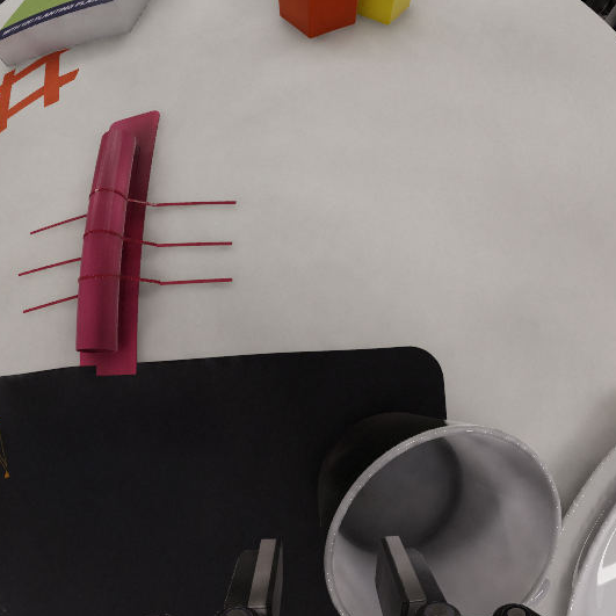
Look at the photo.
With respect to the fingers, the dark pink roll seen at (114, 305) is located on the left.
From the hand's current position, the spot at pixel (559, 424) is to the right.
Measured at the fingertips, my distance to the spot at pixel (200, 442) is 11.9 cm.
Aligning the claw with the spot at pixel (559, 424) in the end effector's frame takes 16.0 cm to the right and 1.6 cm up.
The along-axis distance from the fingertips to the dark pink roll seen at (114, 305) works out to 9.5 cm.
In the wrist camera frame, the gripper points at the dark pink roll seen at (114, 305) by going up.
